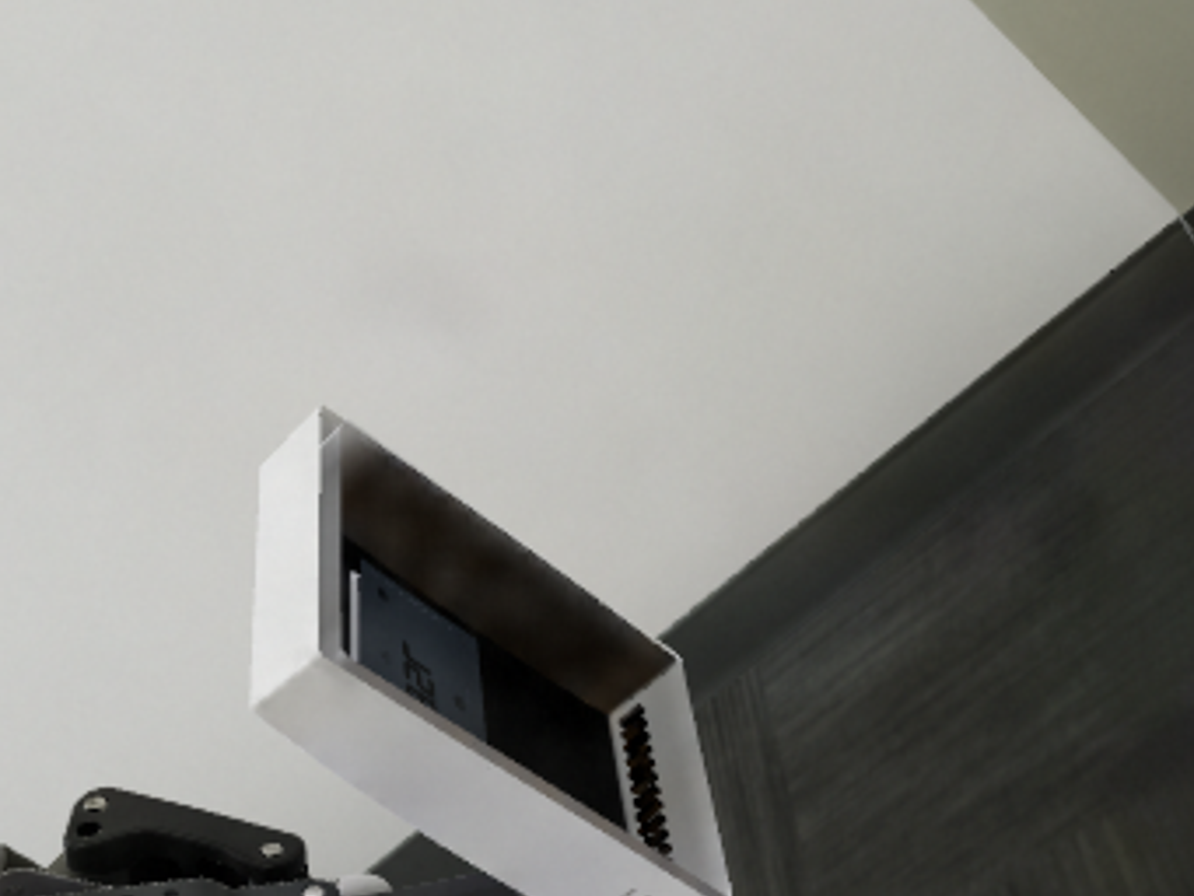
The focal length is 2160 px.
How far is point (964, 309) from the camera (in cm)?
200.5
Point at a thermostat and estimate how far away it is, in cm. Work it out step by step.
Position in the image: (544, 729)
Endpoints: (259, 538), (724, 864)
Size in the image = √((724 − 259)² + (864 − 538)²) = 568 px
Actual size ≈ 12.6 cm
Depth = focal length × actual size / size in the image = 2160 × 12.6 / 568 = 47.9 cm
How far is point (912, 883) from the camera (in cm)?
188.9
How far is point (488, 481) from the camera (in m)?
2.067
